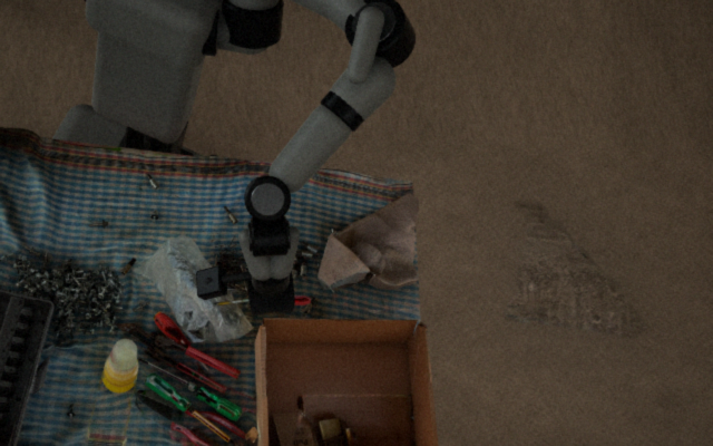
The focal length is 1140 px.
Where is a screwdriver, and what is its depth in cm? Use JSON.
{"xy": [160, 385], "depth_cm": 178.0}
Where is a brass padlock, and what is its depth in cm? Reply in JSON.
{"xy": [331, 429], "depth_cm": 182.9}
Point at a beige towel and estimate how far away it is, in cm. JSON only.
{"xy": [369, 259], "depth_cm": 196.3}
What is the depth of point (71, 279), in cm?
182.9
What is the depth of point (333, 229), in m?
2.002
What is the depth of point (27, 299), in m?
1.789
